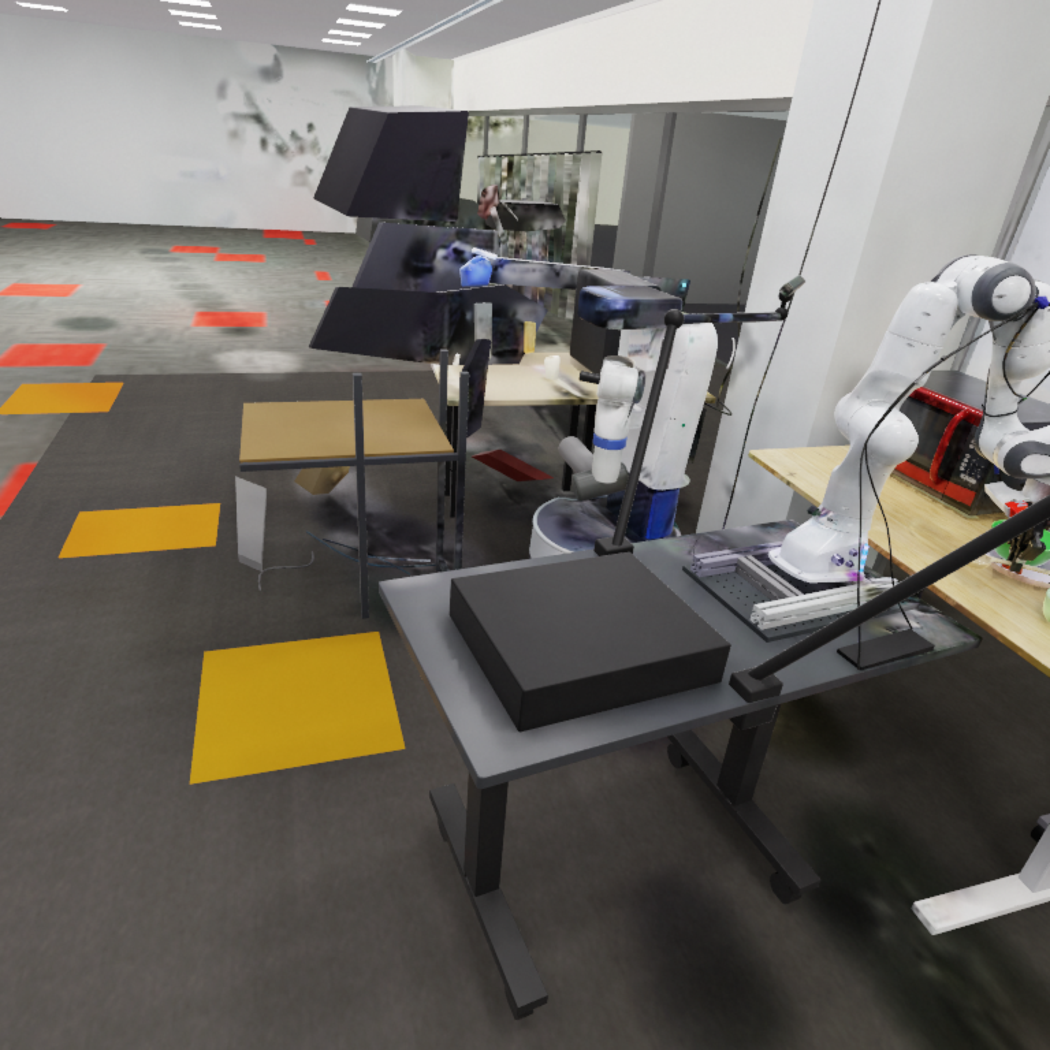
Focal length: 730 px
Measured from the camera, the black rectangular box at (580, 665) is 1.24 meters away.
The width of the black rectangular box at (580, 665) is 0.43 meters.
